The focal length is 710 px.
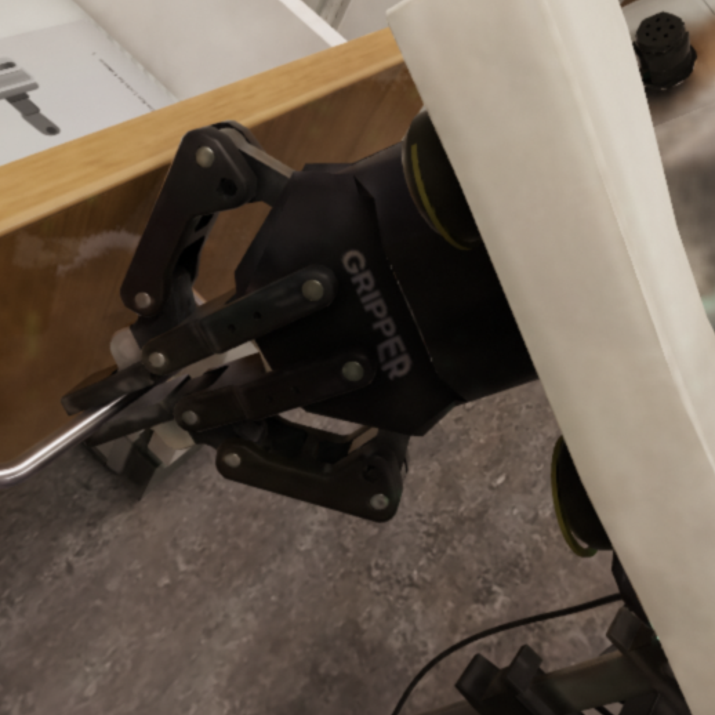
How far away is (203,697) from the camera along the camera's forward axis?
3.009ft

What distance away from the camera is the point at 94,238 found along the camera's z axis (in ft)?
0.668

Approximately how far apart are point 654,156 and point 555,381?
3.6cm

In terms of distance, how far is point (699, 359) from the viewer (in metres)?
0.103

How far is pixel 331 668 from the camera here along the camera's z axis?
1012 millimetres

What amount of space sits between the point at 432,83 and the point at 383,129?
0.878 feet

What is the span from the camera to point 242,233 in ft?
0.986

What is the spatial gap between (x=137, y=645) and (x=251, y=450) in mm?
811

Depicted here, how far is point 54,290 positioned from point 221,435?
0.221 ft

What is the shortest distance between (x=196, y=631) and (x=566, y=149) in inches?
38.74

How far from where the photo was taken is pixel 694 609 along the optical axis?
11.2 cm

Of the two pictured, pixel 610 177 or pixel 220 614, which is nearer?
pixel 610 177

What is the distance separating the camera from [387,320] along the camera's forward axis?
7.73 inches

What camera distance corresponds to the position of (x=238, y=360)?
23.5 cm

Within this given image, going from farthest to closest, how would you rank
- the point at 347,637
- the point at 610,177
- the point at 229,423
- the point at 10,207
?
the point at 347,637, the point at 229,423, the point at 10,207, the point at 610,177

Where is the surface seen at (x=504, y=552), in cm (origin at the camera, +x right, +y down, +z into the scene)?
(25.4, 33.8, 125.6)

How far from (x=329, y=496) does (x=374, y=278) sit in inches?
2.83

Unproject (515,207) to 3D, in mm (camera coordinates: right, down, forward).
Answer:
(21, -20, 94)

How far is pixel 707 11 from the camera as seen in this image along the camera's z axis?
0.143 meters

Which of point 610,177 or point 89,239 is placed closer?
point 610,177

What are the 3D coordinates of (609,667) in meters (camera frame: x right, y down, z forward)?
(0.102, 0.126, 0.297)

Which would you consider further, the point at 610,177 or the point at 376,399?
the point at 376,399

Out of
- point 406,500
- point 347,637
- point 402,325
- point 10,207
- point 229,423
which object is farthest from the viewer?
point 406,500
